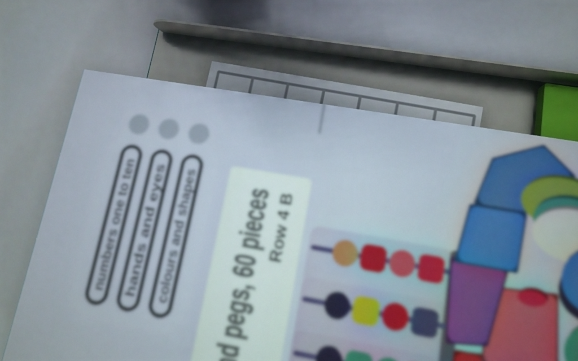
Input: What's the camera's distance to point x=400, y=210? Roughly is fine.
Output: 9 cm
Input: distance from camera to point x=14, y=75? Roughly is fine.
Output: 14 cm
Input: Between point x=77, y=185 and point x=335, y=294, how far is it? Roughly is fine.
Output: 7 cm
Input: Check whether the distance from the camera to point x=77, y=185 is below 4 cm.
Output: no
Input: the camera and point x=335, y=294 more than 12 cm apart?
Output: no
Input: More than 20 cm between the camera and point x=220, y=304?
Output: no
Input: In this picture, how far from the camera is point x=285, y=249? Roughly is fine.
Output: 9 cm
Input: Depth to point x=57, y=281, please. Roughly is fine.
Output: 10 cm
